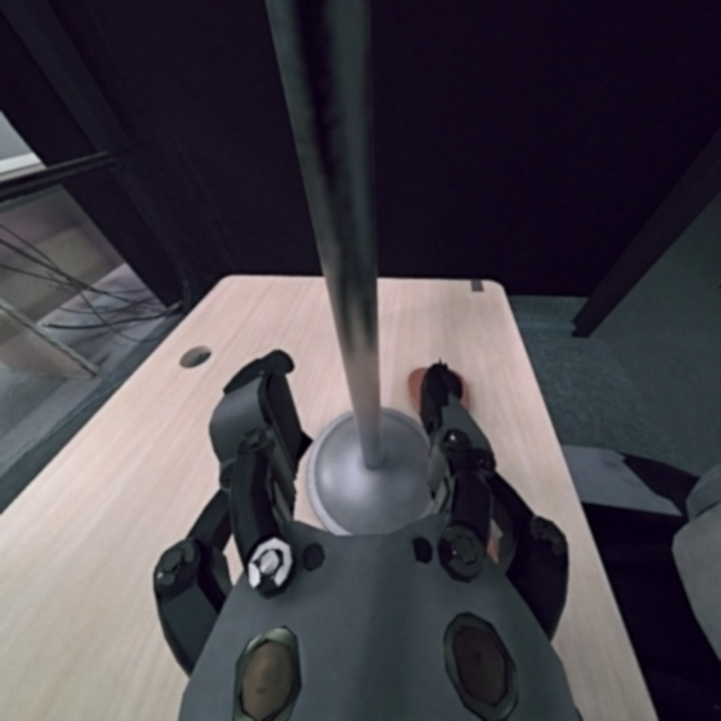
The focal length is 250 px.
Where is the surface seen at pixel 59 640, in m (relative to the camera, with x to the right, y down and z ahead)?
(-0.250, 0.232, 0.203)

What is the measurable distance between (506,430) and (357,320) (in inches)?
10.90

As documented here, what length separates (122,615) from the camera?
0.690ft

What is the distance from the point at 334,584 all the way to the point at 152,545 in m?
0.304

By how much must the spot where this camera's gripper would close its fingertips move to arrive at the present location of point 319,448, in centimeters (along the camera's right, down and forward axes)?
(-4.8, 9.6, 15.5)

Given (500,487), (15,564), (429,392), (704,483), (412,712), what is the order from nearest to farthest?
(412,712) → (500,487) → (429,392) → (704,483) → (15,564)

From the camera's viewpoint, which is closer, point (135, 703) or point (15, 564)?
point (135, 703)

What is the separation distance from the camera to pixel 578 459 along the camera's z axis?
576 mm

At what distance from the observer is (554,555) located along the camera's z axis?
6.4 centimetres

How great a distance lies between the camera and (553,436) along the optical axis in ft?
0.921

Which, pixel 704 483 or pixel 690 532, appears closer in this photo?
pixel 690 532

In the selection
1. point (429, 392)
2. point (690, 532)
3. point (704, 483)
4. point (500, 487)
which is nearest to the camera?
point (500, 487)

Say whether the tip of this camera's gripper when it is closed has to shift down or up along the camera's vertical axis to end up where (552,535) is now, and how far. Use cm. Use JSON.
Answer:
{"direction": "down", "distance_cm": 3.9}

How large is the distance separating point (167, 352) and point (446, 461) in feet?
1.649

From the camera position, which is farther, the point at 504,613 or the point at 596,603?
the point at 596,603

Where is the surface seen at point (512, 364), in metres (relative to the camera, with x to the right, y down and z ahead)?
(0.217, 0.006, 0.351)

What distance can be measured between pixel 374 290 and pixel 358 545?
0.079 meters

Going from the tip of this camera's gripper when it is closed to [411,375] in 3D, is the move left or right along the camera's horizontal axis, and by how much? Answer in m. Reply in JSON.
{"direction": "right", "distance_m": 0.072}

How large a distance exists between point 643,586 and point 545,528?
2.117 ft

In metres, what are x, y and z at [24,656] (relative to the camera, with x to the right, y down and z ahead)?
(-0.273, 0.240, 0.199)

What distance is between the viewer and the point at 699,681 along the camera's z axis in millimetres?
332

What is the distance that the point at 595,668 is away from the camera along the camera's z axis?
174 millimetres

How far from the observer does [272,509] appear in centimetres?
6.3

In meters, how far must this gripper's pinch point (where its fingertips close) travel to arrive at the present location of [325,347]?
0.276

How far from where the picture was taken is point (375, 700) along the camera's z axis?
4.2 centimetres

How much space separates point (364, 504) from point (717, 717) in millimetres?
781

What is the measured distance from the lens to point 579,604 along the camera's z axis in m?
0.194
